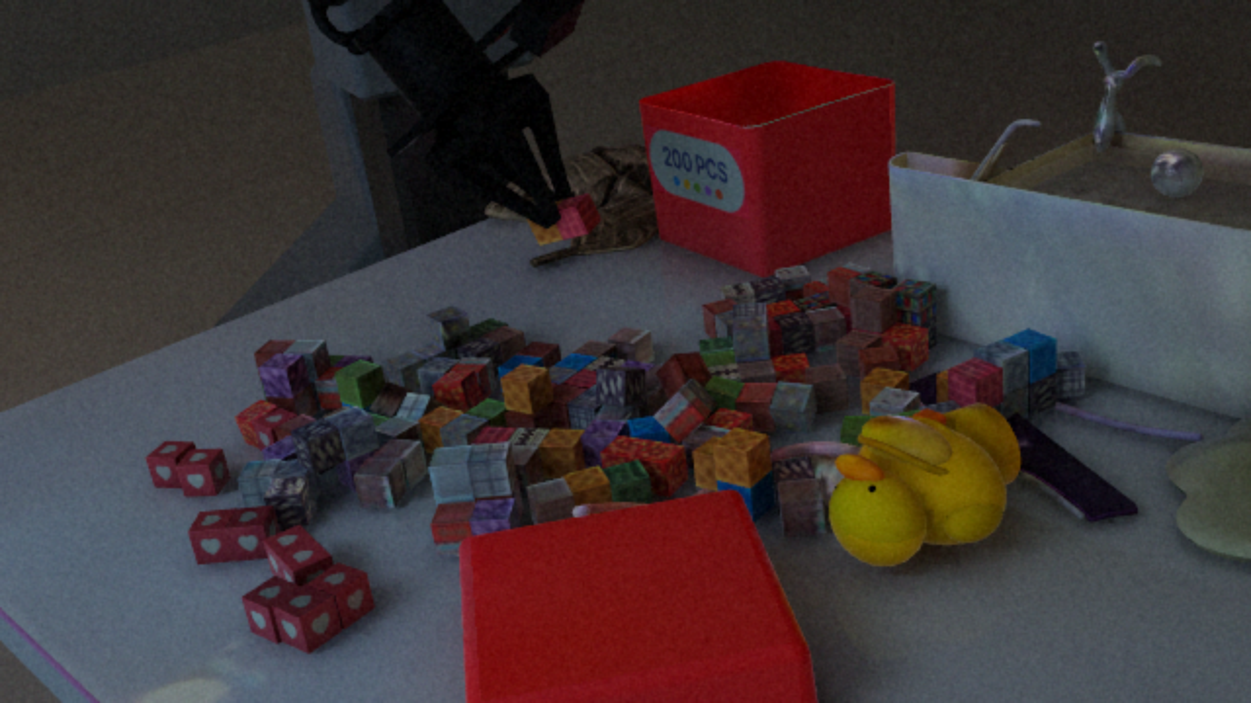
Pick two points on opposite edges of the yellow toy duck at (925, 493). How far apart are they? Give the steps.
Physical size ≈ 6.2 cm
Opposite edges: (912, 414), (934, 544)
Size in the image = √((934 − 912)² + (544 − 414)²) = 132 px
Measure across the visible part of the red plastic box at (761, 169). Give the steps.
Physical size ≈ 18.2 cm
Opposite edges: (652, 187), (894, 149)
Size in the image = √((894 − 652)² + (187 − 149)²) = 245 px
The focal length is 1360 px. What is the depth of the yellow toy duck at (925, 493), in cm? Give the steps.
Depth = focal length × physical size ÷ size in the image = 1360 × 6.2 ÷ 132 = 63.9 cm
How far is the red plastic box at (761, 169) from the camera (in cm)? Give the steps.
Depth = focal length × physical size ÷ size in the image = 1360 × 18.2 ÷ 245 = 101.0 cm
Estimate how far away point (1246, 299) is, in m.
0.67
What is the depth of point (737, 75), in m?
1.06
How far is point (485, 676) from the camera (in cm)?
52.5
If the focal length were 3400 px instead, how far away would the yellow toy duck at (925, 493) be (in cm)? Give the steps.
Depth = focal length × physical size ÷ size in the image = 3400 × 6.2 ÷ 132 = 159.7 cm
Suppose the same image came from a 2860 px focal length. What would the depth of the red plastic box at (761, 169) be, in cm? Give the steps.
Depth = focal length × physical size ÷ size in the image = 2860 × 18.2 ÷ 245 = 212.5 cm
